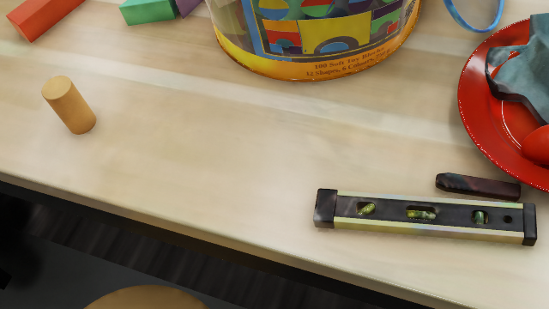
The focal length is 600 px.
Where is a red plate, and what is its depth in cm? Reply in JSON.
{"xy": [486, 112], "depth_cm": 66.8}
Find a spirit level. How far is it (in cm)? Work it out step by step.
Position in the image: (390, 209)
Opposite edges: (315, 209), (536, 225)
Span in pixels = √((536 - 315)² + (225 - 209)²) = 222 px
Real span ≈ 22.0 cm
Depth = focal length × real span / span in pixels = 600 × 22.0 / 222 = 59.5 cm
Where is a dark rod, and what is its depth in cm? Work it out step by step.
Position in the image: (492, 188)
Opposite edges: (435, 180), (520, 192)
Span in pixels = √((520 - 435)² + (192 - 180)²) = 86 px
Real span ≈ 8.5 cm
Depth = focal length × real span / span in pixels = 600 × 8.5 / 86 = 59.3 cm
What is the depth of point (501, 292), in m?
0.578
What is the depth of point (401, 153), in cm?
68.2
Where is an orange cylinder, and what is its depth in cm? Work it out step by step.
Position in the image: (69, 106)
Opposite edges: (49, 79), (89, 131)
Span in pixels = √((89 - 49)² + (131 - 79)²) = 66 px
Real span ≈ 8.3 cm
Depth = focal length × real span / span in pixels = 600 × 8.3 / 66 = 75.5 cm
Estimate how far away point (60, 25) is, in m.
0.910
